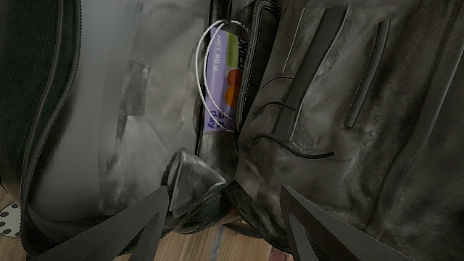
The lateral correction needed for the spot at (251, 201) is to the right.
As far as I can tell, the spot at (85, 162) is 0.168 m from the camera.
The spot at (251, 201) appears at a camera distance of 0.195 m.
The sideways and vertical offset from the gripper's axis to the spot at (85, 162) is 0.137 m left and 0.013 m down.
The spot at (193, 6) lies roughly 0.244 m from the fingertips.
